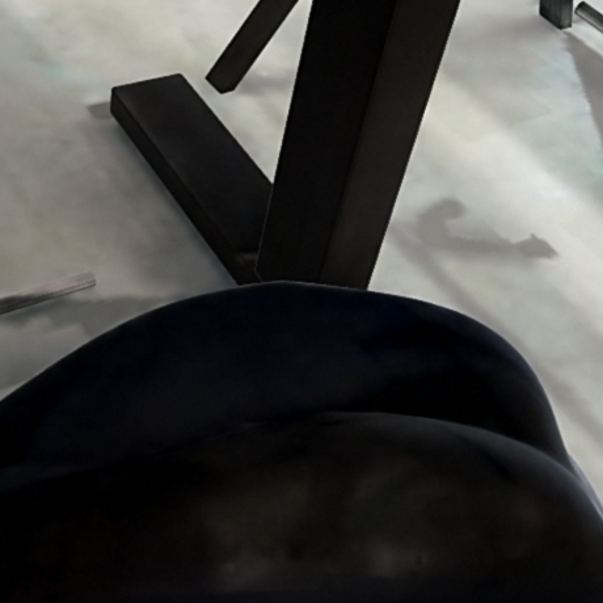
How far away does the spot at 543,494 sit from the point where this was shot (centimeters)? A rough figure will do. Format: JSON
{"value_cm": 39}
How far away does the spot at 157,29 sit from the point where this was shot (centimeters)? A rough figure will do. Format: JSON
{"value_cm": 113}
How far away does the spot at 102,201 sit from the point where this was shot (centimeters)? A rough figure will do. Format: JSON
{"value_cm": 93}
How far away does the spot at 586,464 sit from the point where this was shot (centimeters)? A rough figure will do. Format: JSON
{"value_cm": 83}
